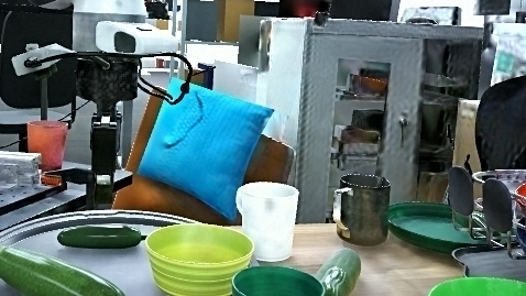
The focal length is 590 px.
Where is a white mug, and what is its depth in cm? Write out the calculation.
Location: (277, 216)
Edge pixels: (267, 182), (267, 261)
Span in pixels = 261 - 182 = 79 px
Physical span ≈ 10.6 cm
Distance from the camera = focal length · physical span / span in pixels = 590 · 10.6 / 79 = 79.2 cm
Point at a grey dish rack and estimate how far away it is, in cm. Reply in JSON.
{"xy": [501, 188], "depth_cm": 63.4}
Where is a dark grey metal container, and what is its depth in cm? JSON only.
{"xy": [365, 206], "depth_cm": 79.0}
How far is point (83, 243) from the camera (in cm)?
72.4
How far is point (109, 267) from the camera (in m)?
0.682
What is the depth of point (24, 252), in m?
0.612
